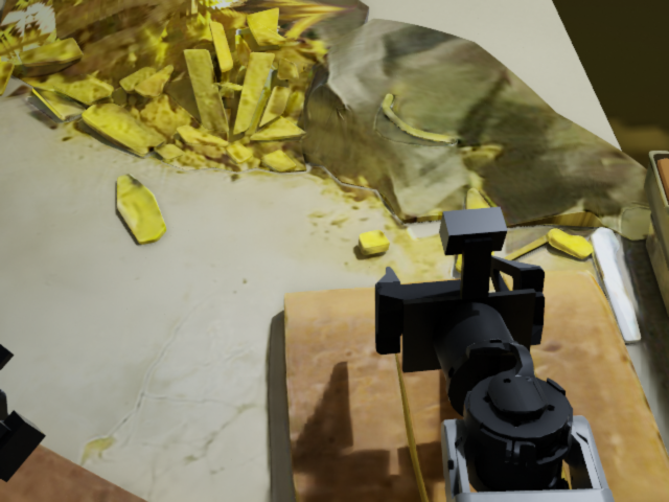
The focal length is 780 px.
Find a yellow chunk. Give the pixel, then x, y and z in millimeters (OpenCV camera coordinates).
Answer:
[134, 203], at (-230, -55, 899)

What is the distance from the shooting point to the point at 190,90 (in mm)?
966

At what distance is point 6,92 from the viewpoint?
1.023 metres

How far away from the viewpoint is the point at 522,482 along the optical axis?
48.3 cm

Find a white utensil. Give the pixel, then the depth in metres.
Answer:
(608,241), 0.870 metres

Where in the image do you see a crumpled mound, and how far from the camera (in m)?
(418, 98), 0.919 m

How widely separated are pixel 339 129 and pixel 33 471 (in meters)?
0.486

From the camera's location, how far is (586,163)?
2.993 ft

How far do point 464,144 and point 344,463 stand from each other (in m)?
0.411

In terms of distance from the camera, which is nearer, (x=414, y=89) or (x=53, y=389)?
(x=53, y=389)

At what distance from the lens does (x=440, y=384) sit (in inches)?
28.54

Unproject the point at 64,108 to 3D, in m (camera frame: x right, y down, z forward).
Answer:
(-0.342, -0.181, 0.990)

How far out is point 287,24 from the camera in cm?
99.9

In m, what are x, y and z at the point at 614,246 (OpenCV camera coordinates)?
(0.310, -0.005, 0.866)

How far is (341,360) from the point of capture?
0.740m

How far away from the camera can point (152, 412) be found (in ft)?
2.451

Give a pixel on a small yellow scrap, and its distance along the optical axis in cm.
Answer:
(574, 247), 86.2 cm

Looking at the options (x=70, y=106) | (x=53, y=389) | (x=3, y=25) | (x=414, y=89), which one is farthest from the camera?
(x=3, y=25)

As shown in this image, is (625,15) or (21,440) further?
(625,15)

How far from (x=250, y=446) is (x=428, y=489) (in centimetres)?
17.2

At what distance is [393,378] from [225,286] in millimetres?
219
